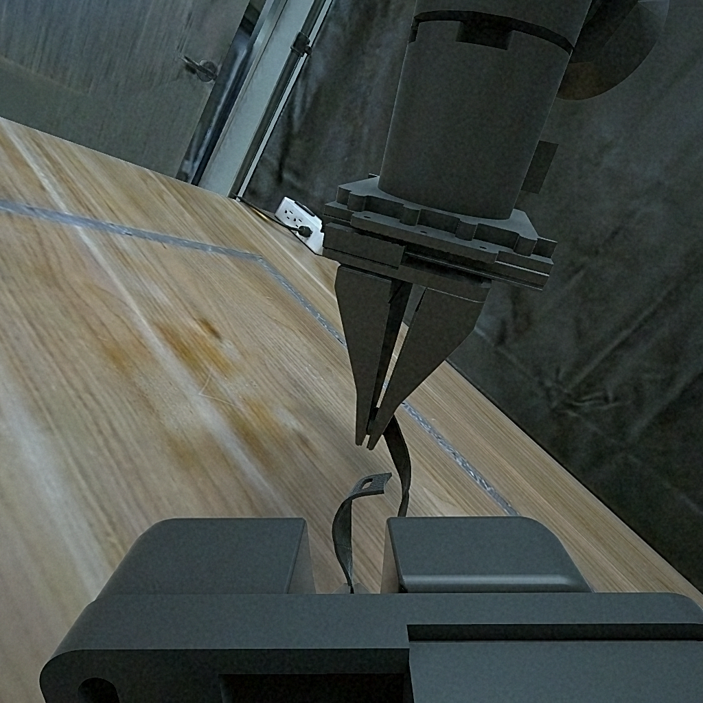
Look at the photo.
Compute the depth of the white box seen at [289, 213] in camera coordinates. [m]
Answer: Approximately 0.794 m
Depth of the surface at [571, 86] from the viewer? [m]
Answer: Approximately 0.185 m
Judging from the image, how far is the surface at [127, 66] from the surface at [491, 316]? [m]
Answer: Approximately 1.713 m
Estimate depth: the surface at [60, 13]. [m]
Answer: Approximately 1.285 m
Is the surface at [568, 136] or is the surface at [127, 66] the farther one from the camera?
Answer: The surface at [127, 66]
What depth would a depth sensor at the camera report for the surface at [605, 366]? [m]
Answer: Approximately 0.584 m
